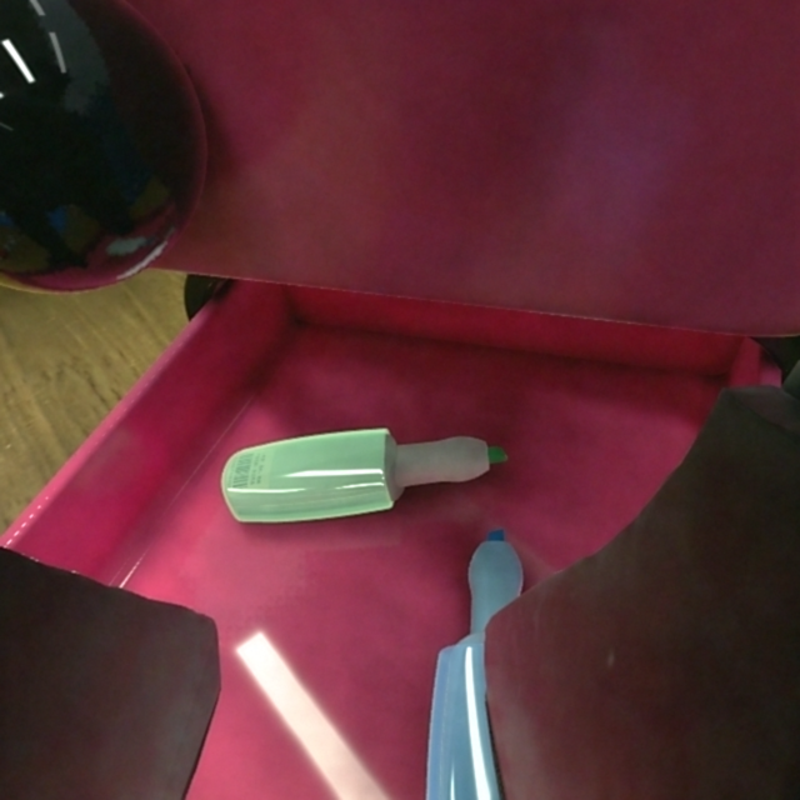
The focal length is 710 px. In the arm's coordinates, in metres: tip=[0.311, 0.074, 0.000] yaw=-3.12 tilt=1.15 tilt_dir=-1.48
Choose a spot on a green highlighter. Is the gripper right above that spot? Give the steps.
Green highlighter: pixel (326, 468)
Where the gripper would land: (417, 778)
Error right in the picture ≈ -0.022 m
Error up in the picture ≈ 0.077 m
Picture right, in the arm's axes = (cos(yaw), sin(yaw)) = (cos(-3.12), sin(-3.12)) = (-1.000, -0.022)
Picture up, in the arm's axes = (-sin(yaw), cos(yaw)) = (0.022, -1.000)
Move = error right · picture right + error up · picture up = -0.022 · (-1.000, -0.022) + 0.077 · (0.022, -1.000) = (0.024, -0.077) m
Target = tip + move = (0.311, 0.074) + (0.024, -0.077) = (0.335, -0.003) m
Length of the move = √(0.024² + (-0.077)²) = 0.081 m
Lined up (within 0.02 m)? 0.081 ≥ 0.02, so no
